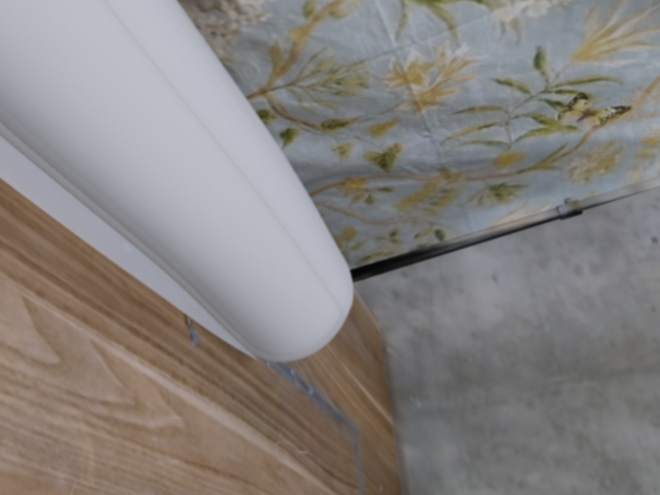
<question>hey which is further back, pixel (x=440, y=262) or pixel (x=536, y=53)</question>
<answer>Of pixel (x=440, y=262) and pixel (x=536, y=53), the one sitting further away is pixel (x=440, y=262).</answer>
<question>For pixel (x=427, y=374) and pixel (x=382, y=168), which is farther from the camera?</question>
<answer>From the camera's viewpoint, the farther of pixel (x=427, y=374) and pixel (x=382, y=168) is pixel (x=427, y=374).</answer>
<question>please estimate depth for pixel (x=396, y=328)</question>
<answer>The distance from the camera to pixel (x=396, y=328) is 46.5 inches.</answer>
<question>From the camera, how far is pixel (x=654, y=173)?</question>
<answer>From the viewpoint of this photo, pixel (x=654, y=173) is 39.3 inches away.</answer>
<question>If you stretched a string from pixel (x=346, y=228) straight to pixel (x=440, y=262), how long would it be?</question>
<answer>The distance from pixel (x=346, y=228) to pixel (x=440, y=262) is 10.6 inches.</answer>
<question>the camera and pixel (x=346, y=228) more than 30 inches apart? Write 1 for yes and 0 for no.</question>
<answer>1</answer>
